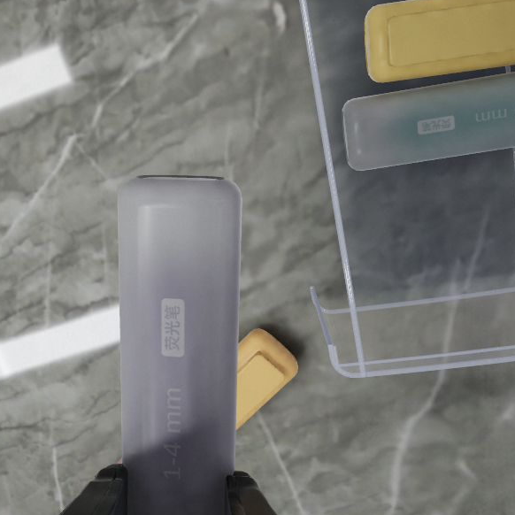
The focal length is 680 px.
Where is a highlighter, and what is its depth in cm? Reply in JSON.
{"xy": [180, 387], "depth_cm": 12.8}
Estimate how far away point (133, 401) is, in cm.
13.1
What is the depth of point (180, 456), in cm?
13.1
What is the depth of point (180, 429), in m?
0.130
